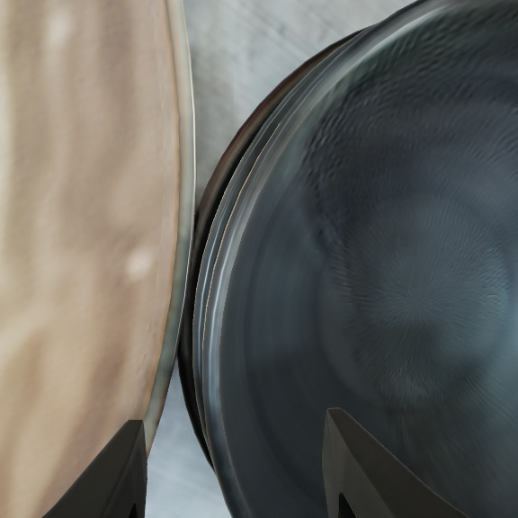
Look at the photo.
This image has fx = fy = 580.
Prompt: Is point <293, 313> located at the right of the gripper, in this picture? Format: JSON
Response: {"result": true}

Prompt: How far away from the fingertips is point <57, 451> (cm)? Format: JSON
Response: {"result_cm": 5.8}

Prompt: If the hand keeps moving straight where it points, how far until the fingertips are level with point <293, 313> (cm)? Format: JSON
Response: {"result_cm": 7.0}

